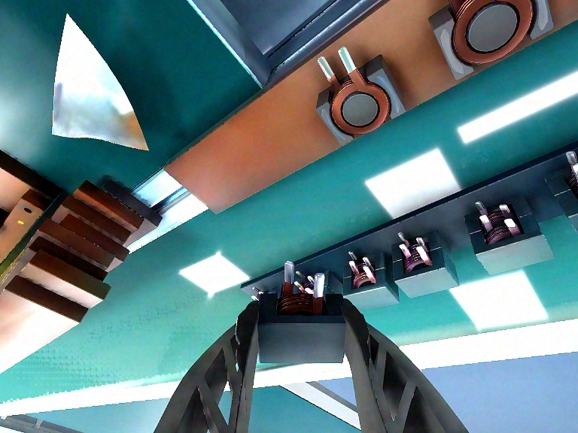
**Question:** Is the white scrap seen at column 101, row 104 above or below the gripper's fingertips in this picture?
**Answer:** Above

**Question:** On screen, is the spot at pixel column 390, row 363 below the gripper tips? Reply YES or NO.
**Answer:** YES

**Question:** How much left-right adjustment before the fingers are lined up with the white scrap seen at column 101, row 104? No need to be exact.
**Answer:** Left: 0.10m

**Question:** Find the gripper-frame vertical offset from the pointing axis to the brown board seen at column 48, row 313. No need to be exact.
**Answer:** Down: 0.06m

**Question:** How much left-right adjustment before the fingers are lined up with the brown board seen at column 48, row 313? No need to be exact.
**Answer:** Left: 0.16m

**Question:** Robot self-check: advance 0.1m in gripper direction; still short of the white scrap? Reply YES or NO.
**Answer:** NO

